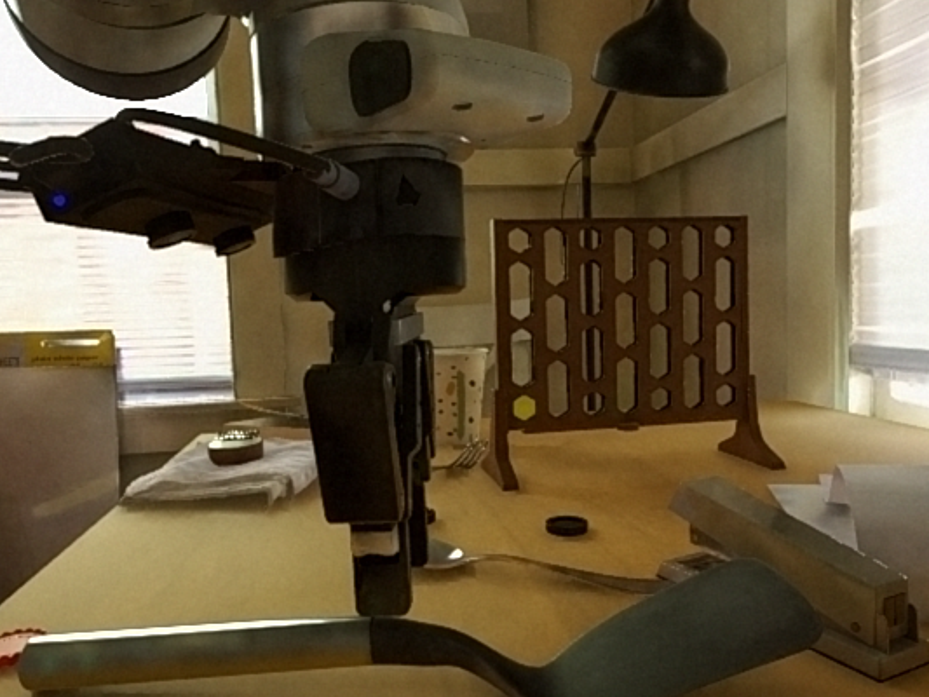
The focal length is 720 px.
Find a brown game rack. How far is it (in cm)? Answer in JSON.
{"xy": [745, 382], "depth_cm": 72.2}
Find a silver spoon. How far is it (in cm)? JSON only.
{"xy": [642, 586], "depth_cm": 41.6}
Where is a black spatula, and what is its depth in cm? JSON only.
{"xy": [663, 640], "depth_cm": 29.7}
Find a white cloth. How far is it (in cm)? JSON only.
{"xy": [284, 460], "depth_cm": 67.8}
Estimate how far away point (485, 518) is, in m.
0.56
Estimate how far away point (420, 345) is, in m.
0.31
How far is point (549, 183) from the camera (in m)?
1.78
